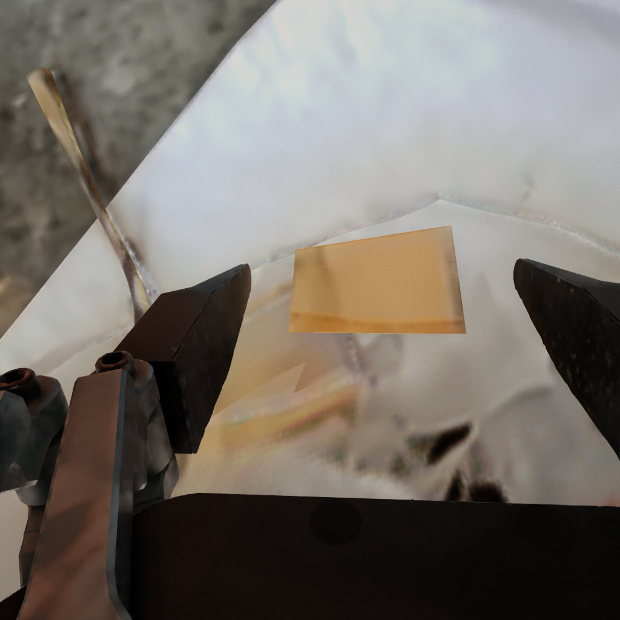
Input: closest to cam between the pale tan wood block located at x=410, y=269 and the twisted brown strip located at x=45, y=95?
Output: The pale tan wood block
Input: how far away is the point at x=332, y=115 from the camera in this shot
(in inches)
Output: Around 7.0 in
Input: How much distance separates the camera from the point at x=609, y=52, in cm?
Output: Around 17.0 cm
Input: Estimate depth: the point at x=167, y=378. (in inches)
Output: Around 2.9 in
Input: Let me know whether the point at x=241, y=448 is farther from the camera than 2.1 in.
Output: Yes
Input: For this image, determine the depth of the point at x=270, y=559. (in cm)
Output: Around 4.0 cm
